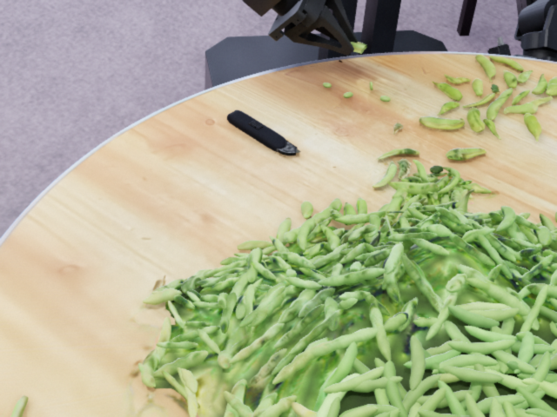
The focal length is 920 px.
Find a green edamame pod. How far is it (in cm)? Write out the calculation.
Position in the image: (462, 154)
Endpoints: (445, 154), (469, 154)
Apparent span = 469 − 445 = 24 px
Physical span ≈ 2.9 cm
Distance = focal length × physical span / apparent span = 920 × 2.9 / 24 = 111.2 cm
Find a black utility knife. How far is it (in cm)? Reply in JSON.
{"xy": [284, 148], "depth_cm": 111.2}
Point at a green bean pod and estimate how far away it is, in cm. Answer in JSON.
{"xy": [532, 128], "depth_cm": 117.8}
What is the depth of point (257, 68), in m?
2.193
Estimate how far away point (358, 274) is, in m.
0.840
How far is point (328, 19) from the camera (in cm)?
114.5
